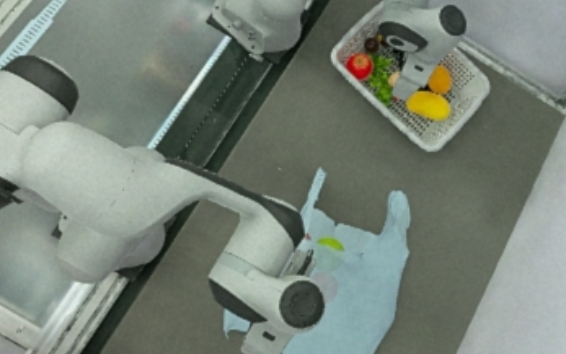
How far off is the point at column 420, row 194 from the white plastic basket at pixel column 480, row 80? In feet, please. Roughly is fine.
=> 1ft
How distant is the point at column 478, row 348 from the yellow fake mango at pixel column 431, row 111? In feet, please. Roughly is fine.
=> 2ft
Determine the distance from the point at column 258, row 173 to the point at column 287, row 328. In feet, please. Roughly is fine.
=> 2ft
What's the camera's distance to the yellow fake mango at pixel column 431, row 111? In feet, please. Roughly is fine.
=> 5ft
